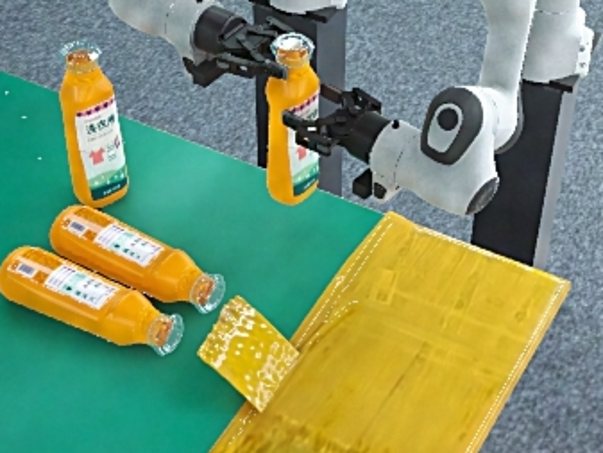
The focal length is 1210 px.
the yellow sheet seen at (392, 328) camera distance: 185 cm
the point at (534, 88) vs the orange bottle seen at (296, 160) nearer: the orange bottle seen at (296, 160)
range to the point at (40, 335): 185 cm
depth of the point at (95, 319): 180 cm
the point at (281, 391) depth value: 176 cm
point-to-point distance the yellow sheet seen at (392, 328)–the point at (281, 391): 21 cm
